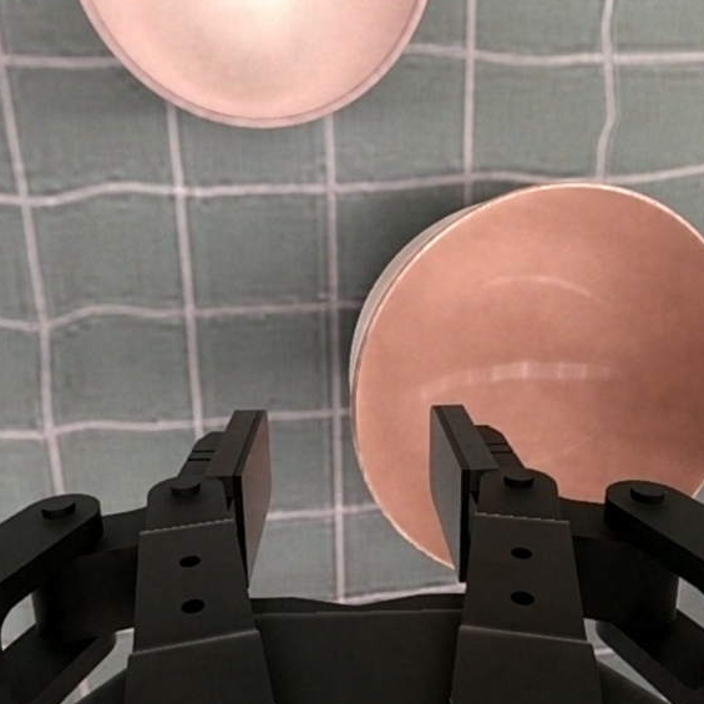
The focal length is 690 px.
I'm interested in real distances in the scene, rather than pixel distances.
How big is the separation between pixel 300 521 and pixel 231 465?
0.137 metres

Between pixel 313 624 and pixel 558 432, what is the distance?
0.601ft

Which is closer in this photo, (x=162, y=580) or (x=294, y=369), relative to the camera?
(x=162, y=580)

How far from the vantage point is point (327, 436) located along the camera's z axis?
0.247 m

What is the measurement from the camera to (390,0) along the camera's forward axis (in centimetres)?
15.8

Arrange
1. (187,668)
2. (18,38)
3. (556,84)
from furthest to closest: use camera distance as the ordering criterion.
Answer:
(556,84) > (18,38) > (187,668)

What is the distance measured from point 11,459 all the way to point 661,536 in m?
0.203

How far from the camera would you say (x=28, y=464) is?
228 mm

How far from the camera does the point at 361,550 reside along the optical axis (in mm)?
261

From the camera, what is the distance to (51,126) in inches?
8.11

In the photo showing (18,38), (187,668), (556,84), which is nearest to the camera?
(187,668)

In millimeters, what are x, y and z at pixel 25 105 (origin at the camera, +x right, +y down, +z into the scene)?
(-96, -73, 203)

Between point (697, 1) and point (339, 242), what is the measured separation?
14.3 cm

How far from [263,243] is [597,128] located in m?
0.119

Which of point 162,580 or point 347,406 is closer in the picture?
point 162,580

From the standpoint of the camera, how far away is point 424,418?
0.784ft

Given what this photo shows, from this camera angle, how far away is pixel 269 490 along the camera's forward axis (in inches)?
6.16

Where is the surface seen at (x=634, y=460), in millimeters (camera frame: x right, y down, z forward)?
(93, 36, 230)

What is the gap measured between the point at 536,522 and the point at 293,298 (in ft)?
0.507

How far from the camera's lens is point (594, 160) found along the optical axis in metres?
0.239

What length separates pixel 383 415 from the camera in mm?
225

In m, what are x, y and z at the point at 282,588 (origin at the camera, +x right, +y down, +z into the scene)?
(-0.026, 0.089, 0.259)

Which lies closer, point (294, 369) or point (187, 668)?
point (187, 668)
